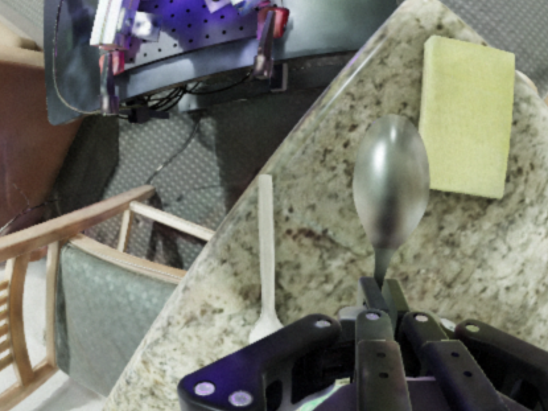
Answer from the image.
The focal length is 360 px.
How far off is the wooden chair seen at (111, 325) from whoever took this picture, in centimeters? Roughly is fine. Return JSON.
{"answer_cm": 72}
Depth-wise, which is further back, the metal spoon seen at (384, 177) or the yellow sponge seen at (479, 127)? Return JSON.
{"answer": "yellow sponge"}
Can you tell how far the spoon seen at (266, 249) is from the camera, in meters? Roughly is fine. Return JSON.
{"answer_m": 0.29}
